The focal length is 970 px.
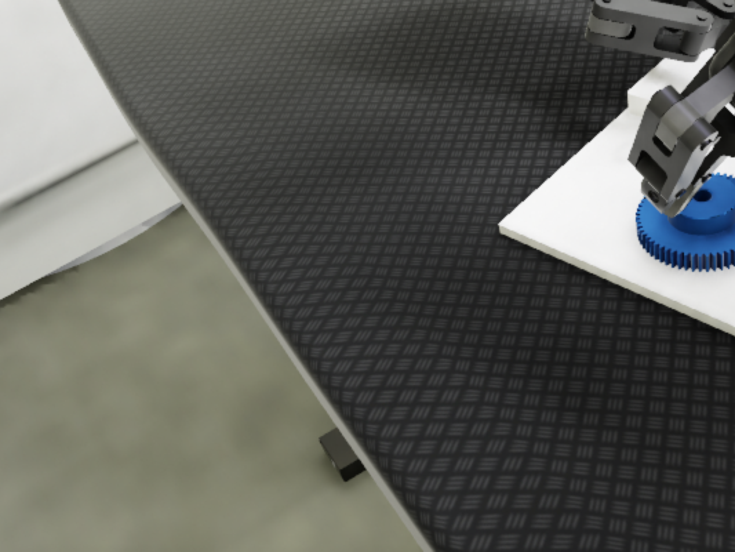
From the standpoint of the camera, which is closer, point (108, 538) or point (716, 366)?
point (716, 366)

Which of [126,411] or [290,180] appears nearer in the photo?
[290,180]

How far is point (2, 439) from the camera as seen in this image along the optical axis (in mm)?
1579

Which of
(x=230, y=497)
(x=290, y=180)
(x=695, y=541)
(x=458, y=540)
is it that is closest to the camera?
(x=695, y=541)

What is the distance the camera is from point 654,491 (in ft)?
1.250

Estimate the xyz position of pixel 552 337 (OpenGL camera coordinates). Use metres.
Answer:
(0.086, -0.029, -0.452)

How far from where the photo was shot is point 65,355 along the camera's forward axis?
169.3cm

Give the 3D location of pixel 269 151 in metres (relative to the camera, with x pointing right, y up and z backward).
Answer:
(-0.063, 0.081, -0.627)

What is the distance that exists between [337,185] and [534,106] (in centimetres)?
13.0

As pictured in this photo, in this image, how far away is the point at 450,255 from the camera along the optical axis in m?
0.511

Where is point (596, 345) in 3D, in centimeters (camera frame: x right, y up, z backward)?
(10.5, -3.2, -44.2)

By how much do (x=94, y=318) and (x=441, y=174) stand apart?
1.307 m

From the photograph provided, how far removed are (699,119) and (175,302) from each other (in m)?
1.459

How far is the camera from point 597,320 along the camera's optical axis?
0.453 metres

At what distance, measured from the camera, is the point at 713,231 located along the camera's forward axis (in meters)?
0.451

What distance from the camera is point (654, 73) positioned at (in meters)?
0.550

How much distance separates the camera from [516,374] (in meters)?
0.441

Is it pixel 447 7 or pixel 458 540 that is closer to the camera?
pixel 458 540

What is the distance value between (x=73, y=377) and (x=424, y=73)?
46.19 inches

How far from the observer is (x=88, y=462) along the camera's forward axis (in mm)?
1494

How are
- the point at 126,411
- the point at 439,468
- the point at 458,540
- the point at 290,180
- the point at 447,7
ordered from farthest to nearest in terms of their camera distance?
1. the point at 126,411
2. the point at 447,7
3. the point at 290,180
4. the point at 439,468
5. the point at 458,540

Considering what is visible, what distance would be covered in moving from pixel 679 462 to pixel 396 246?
199 mm

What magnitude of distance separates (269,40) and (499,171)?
0.875 feet
